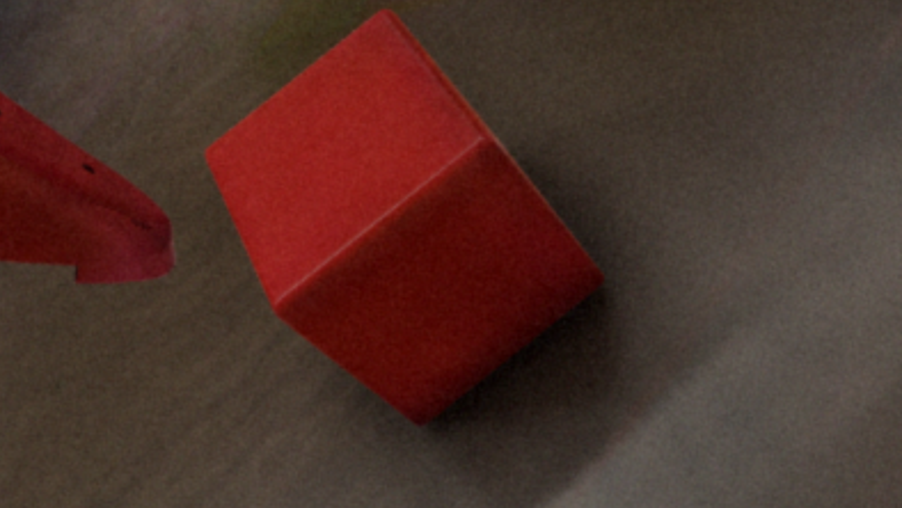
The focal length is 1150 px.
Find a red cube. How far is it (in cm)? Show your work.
Pixel: (442, 294)
Opposite edges: (278, 91), (497, 365)
Span in pixels = sqrt((497 - 278)**2 + (365 - 91)**2) = 351 px
True span ~ 5.2 cm
Depth = focal length * true span / span in pixels = 1150 * 5.2 / 351 = 17.0 cm
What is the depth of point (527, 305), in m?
0.17
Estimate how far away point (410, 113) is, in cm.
15.4
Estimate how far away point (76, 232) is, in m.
0.11
